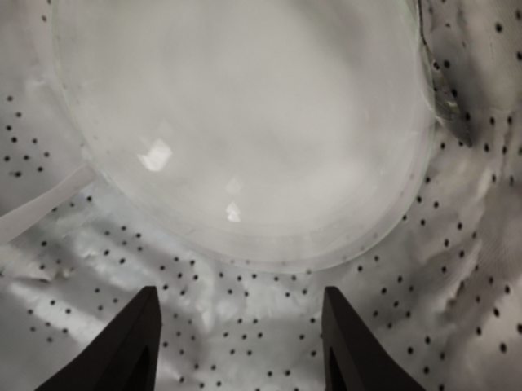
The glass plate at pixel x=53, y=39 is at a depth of 28.6 centimetres.
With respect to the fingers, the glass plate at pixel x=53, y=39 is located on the left.
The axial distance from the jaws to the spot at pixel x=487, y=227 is 9.3 centimetres.
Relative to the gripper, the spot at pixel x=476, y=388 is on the right.
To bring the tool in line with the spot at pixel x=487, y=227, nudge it right.
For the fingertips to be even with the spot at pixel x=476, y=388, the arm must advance 4.3 centimetres.
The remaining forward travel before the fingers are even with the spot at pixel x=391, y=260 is 13.7 centimetres.
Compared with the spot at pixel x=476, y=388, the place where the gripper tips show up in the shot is higher.
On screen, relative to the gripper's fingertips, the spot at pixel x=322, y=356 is lower.
